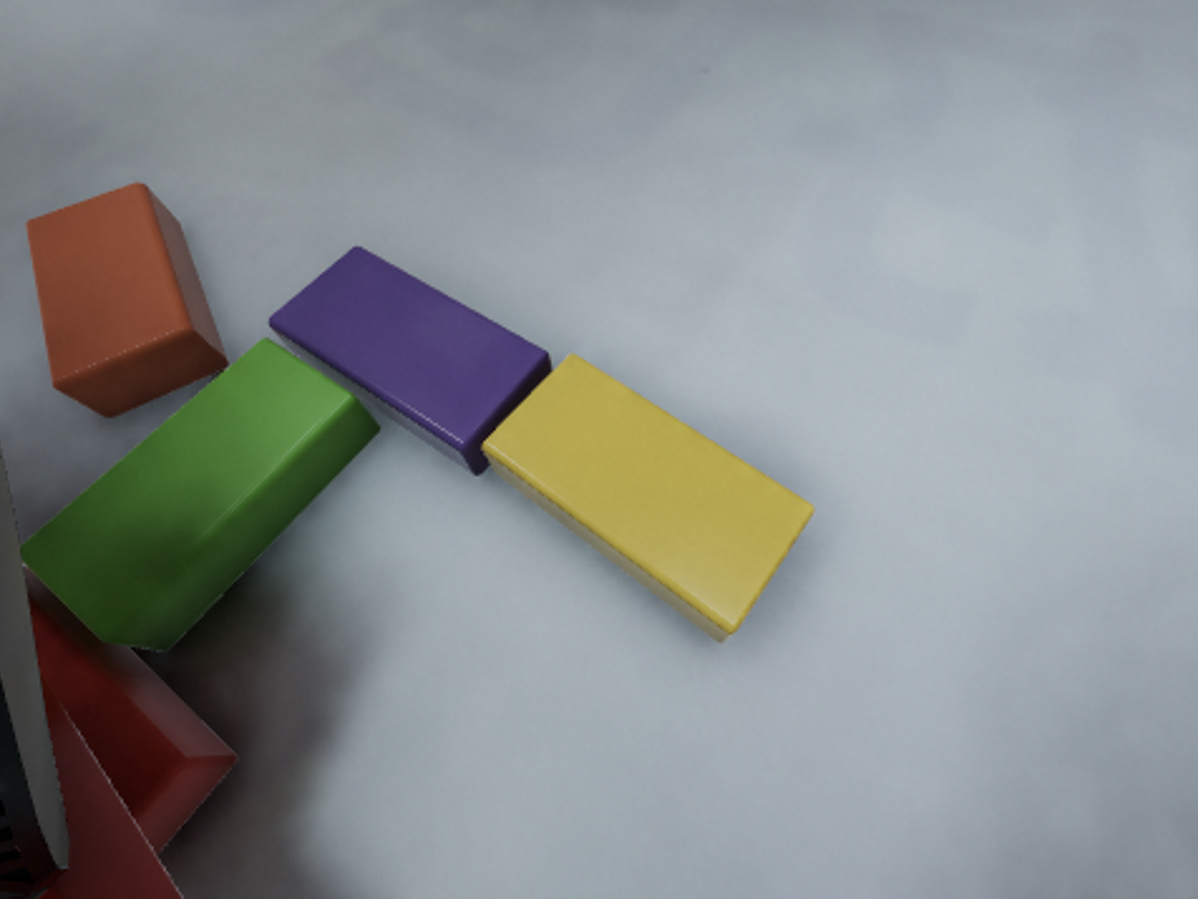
the pale yellow short block at 575,452, width Somewhere near 3.1 centimetres.
the green short block at 237,487, width Somewhere near 3.3 centimetres.
What is the real-world size of the pale yellow short block at 575,452 at its longest? Best guess, 6.0 centimetres.
